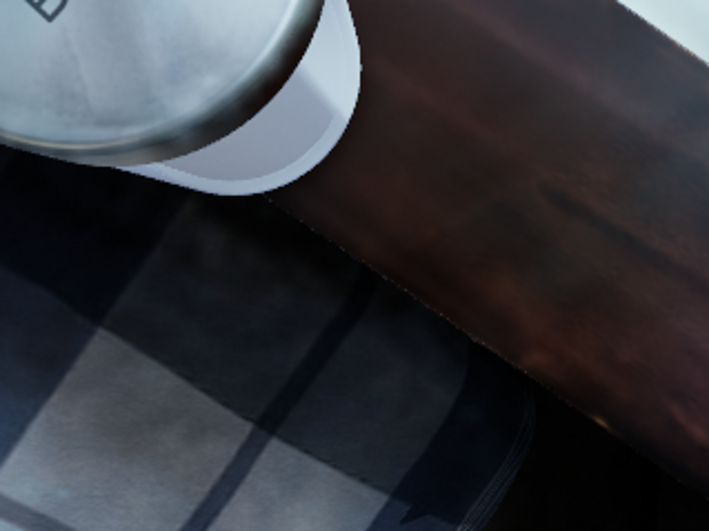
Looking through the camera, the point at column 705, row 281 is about 18.4 cm away.
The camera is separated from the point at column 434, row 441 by 48.5 cm.
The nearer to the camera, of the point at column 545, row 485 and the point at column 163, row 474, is the point at column 163, row 474.
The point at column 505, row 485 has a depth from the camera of 57.2 cm.
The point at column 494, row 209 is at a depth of 18.6 cm.
